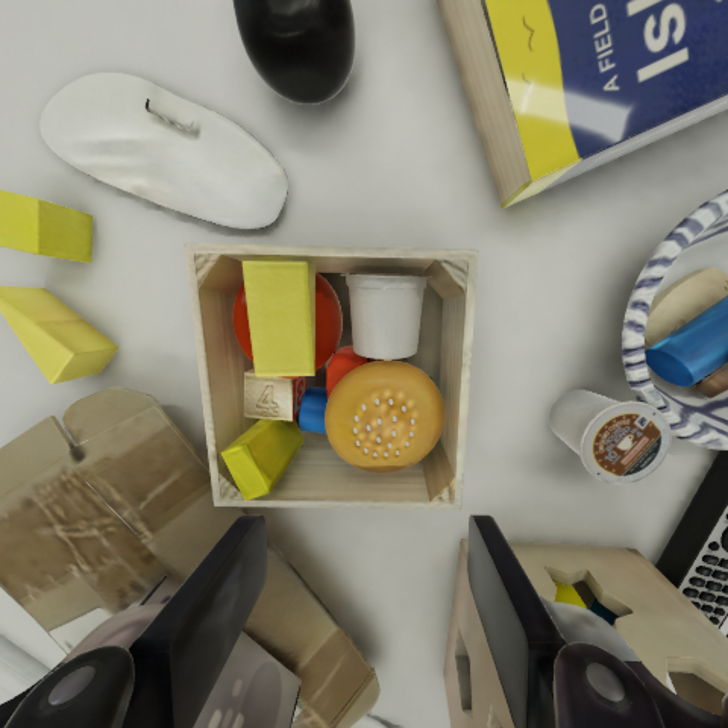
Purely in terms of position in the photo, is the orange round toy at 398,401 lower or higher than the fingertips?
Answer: higher
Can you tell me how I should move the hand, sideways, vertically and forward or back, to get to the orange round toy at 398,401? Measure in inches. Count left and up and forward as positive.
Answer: [-0.5, 1.1, 2.5]
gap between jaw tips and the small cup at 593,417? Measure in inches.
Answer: 5.5
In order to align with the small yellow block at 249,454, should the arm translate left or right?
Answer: left
